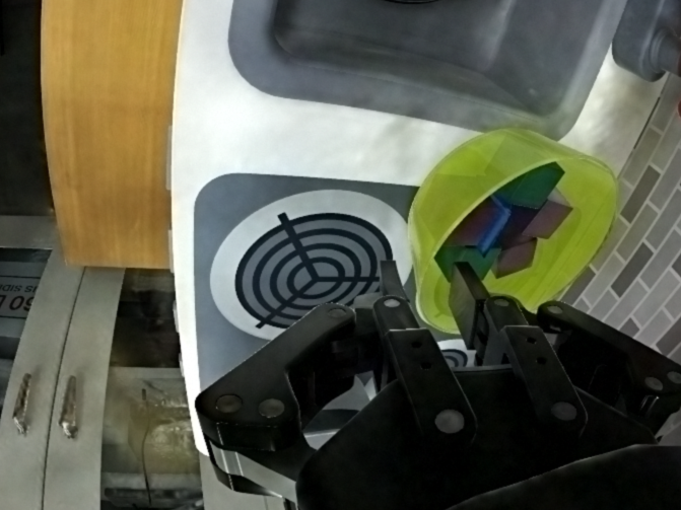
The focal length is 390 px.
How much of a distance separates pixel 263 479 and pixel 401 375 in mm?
39

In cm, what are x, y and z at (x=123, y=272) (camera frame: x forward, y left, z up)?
(92.0, 56.5, -4.6)

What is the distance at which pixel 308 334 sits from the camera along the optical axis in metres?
0.107

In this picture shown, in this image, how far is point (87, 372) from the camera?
68.8 cm

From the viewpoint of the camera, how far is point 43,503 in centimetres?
46.2

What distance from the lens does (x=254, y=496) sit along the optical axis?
0.611 m

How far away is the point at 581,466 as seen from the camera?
36 mm

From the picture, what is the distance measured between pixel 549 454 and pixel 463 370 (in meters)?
0.034

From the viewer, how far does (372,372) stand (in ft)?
0.414

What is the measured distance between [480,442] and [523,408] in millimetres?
16

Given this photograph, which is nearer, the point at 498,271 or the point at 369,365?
the point at 369,365

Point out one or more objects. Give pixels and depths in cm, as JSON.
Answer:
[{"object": "blue block", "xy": [488, 238], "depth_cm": 18.5}]

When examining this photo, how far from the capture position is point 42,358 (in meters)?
0.667

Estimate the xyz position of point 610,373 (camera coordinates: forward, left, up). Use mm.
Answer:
(101, -86, -38)

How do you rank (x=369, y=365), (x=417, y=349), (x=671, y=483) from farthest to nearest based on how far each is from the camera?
(x=369, y=365) > (x=417, y=349) > (x=671, y=483)

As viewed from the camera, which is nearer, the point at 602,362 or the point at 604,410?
the point at 604,410

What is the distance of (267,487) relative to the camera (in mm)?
76

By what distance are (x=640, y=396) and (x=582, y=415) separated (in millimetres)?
29
